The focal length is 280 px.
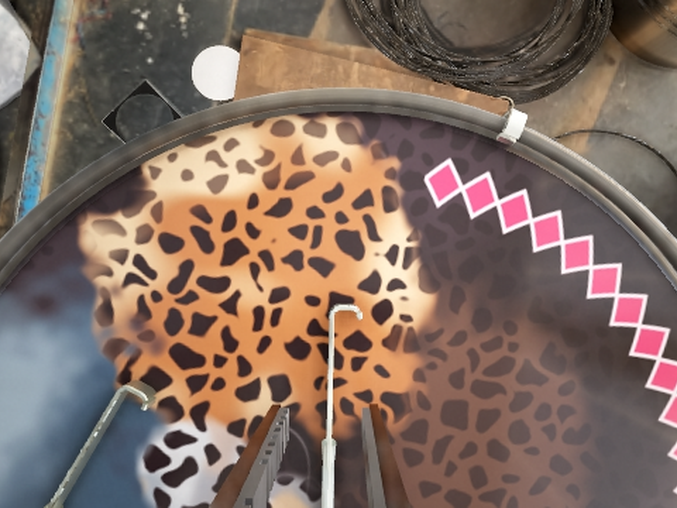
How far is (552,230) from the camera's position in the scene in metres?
0.14

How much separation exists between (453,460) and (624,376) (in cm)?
9.4

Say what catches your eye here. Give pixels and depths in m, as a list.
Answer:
- white rod (327, 474): 0.127 m

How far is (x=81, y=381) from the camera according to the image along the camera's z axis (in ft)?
0.44

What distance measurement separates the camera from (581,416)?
13.6 cm

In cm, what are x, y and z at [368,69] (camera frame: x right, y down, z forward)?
(6.4, -37.7, 57.6)

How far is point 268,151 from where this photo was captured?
0.14m

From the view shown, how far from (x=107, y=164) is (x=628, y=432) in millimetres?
277

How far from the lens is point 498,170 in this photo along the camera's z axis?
13.8 cm

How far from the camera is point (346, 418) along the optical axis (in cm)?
13.4

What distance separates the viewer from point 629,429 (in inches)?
5.34

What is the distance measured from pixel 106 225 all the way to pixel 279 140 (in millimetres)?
90

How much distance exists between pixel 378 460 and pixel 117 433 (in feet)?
0.41

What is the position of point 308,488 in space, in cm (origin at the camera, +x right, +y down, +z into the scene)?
(-1.4, 10.9, 13.3)

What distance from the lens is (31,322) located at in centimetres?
13.3
